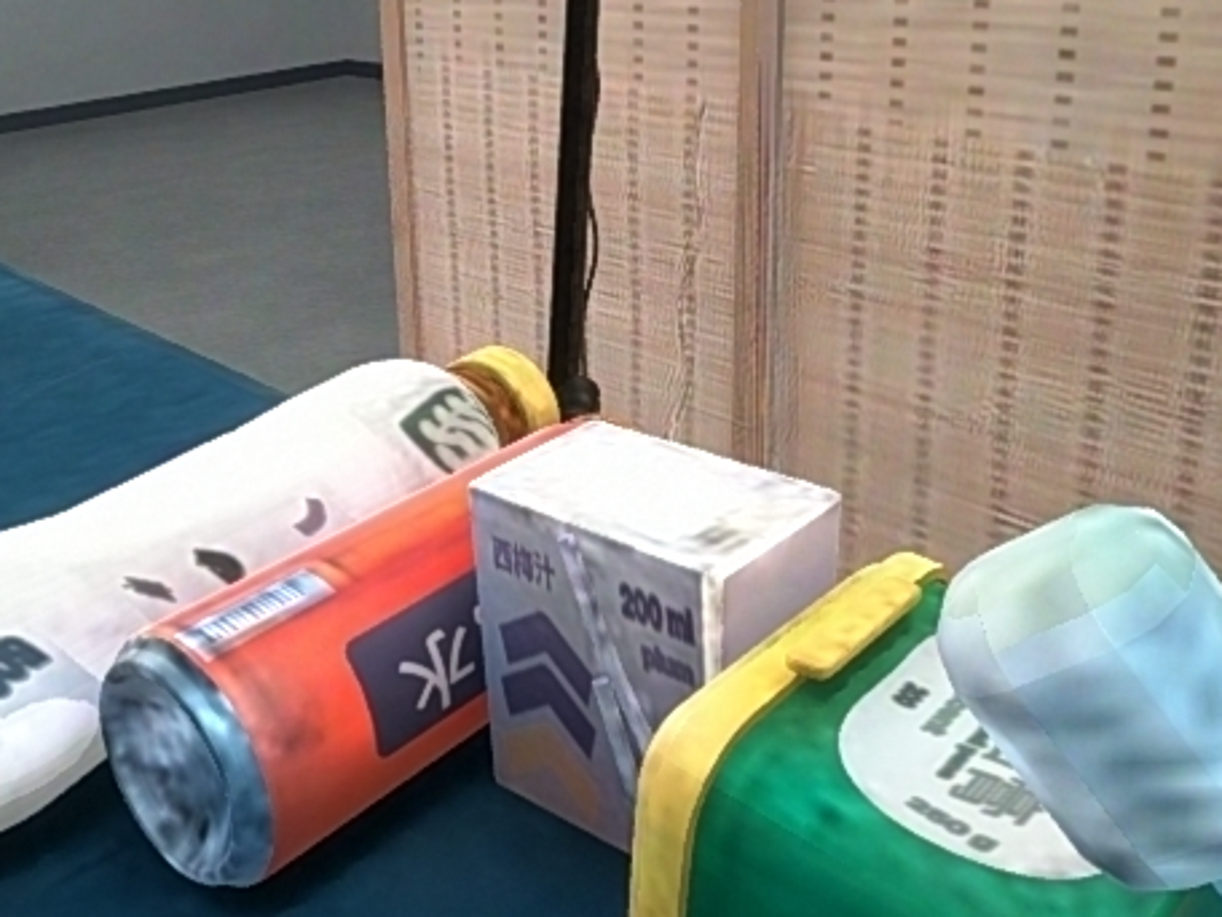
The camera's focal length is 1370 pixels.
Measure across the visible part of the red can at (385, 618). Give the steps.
True span ≈ 5.3 cm
Opposite edges: (341, 531), (451, 747)
Span in pixels = √((451 - 341)² + (747 - 531)²) = 242 px
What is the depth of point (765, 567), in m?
0.253
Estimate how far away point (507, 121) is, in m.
1.312
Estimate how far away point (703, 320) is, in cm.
118.0
